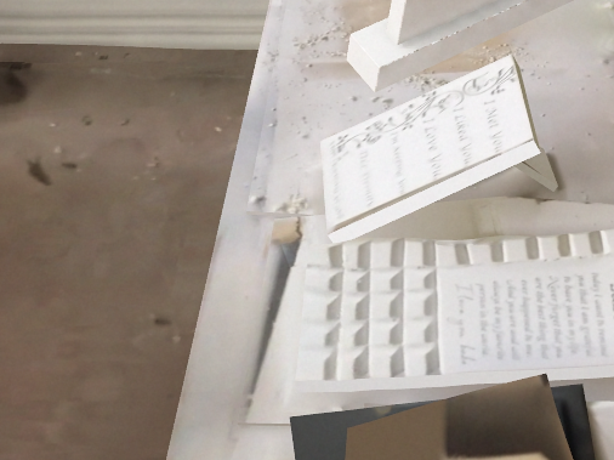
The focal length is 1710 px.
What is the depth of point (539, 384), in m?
1.258
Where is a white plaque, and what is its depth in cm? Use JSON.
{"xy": [473, 6], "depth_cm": 158.0}
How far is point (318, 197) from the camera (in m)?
1.521
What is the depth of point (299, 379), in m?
1.347
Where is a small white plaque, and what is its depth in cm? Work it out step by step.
Location: (356, 160)
Endpoints: (324, 190), (533, 122)
Apparent span = √((533 − 324)² + (190 − 122)²) = 220 px
Physical span ≈ 19.6 cm
Distance from the camera = focal length × physical span / apparent span = 1710 × 19.6 / 220 = 152.3 cm
